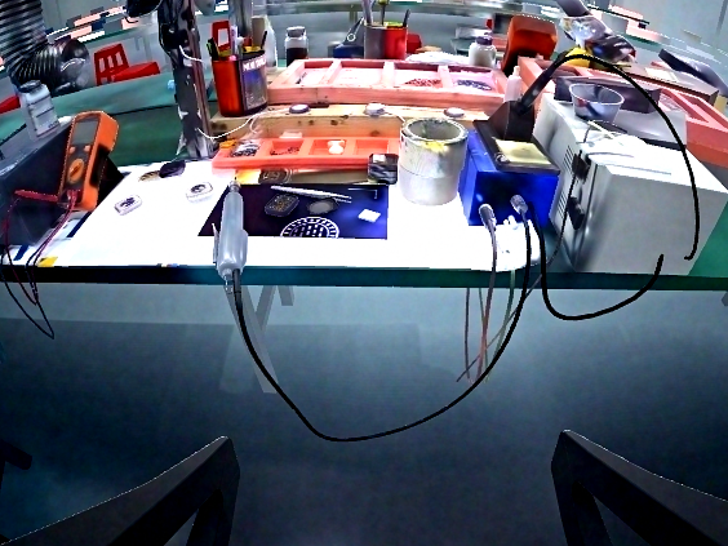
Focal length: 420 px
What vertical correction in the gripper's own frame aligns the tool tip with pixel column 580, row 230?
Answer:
Down 3.2 cm
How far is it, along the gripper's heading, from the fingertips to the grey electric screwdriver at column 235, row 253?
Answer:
Roughly 37.5 cm
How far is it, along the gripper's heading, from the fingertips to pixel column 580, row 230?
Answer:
Roughly 38.1 cm
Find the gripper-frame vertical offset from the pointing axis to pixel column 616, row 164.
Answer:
Up 5.4 cm
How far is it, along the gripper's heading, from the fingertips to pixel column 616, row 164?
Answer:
Roughly 34.0 cm
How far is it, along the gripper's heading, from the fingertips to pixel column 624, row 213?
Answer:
Roughly 34.2 cm
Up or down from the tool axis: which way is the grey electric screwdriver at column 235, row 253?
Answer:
Down
